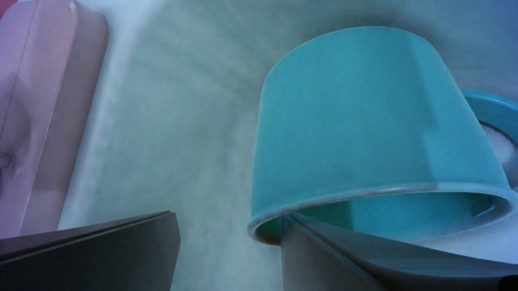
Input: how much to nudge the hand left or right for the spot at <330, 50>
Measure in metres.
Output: Something like 0.023 m to the right.
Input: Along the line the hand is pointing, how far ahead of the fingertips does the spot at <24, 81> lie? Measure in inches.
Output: About 1.3 in, forward only.
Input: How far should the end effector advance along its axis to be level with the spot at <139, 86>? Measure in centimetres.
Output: 3.2 cm forward.
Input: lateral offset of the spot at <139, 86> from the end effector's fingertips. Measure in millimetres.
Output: 28 mm to the left or so.
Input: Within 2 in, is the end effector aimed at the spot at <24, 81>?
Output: no
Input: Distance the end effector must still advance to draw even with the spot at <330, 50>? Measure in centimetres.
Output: Close to 0.9 cm.
